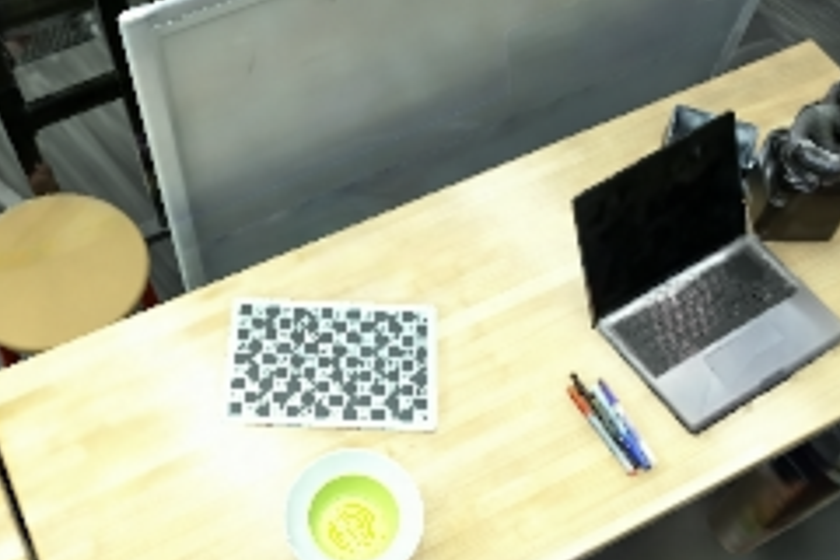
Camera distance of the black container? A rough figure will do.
Approximately 146 centimetres
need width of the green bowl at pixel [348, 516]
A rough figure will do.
Approximately 12 centimetres
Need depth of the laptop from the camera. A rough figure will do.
Approximately 147 centimetres
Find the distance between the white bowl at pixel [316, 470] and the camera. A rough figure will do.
Approximately 130 centimetres
